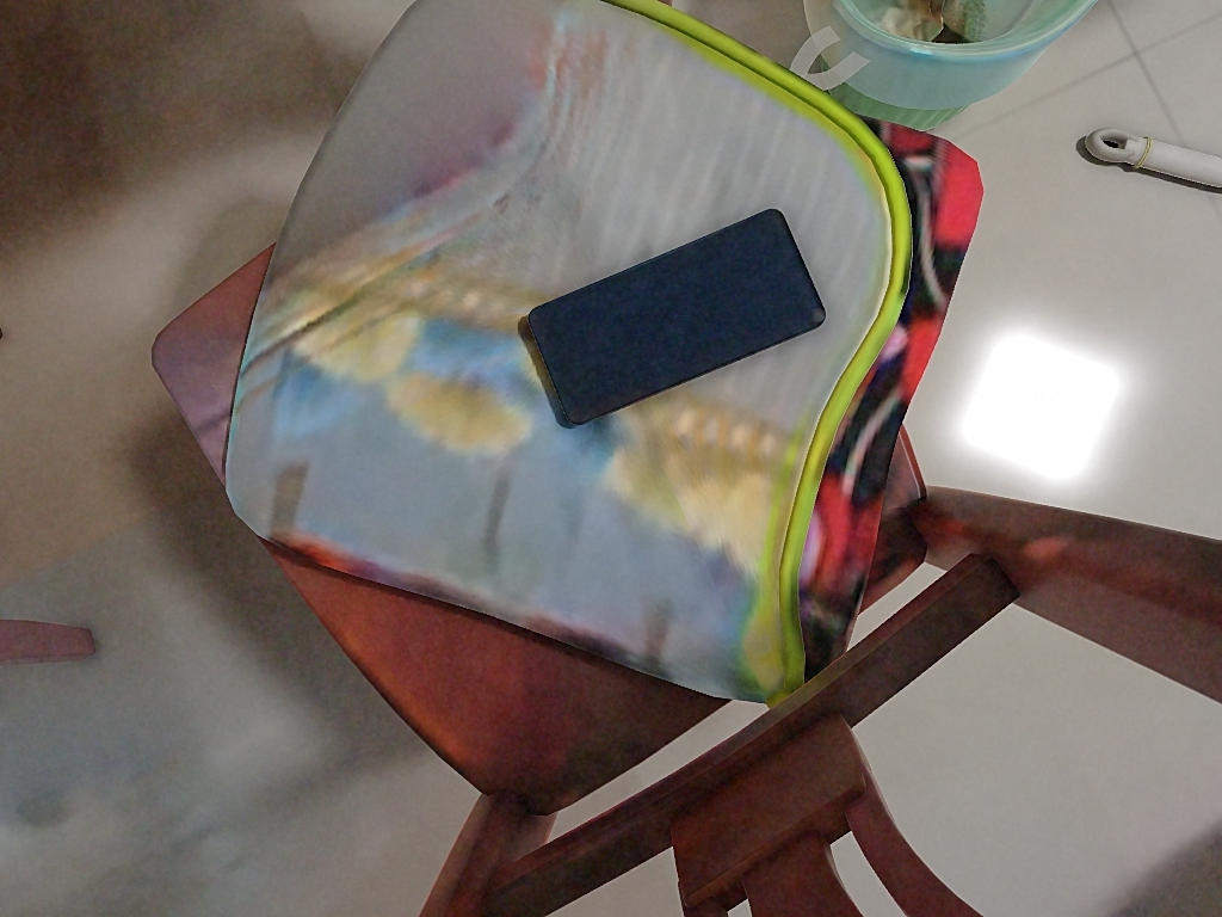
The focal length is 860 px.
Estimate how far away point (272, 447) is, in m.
0.516
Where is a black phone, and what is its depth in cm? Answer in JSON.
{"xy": [658, 322], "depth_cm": 47.7}
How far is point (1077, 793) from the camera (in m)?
0.891
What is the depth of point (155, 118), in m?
1.023
